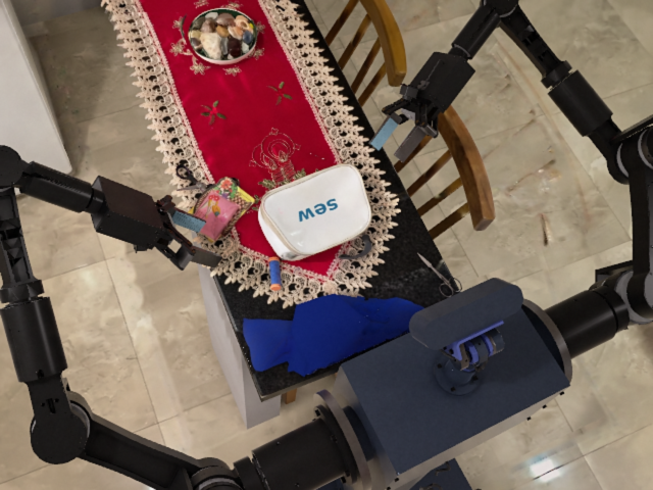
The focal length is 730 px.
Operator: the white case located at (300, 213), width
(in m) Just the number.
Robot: 0.14
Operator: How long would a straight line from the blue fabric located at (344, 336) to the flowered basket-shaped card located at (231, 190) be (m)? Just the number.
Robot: 0.35
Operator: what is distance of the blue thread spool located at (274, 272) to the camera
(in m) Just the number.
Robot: 1.28
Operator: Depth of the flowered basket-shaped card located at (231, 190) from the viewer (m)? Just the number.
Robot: 1.36
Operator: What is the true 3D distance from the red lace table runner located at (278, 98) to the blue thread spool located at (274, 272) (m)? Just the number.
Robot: 0.40
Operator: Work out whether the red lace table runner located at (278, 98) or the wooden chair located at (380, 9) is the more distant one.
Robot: wooden chair
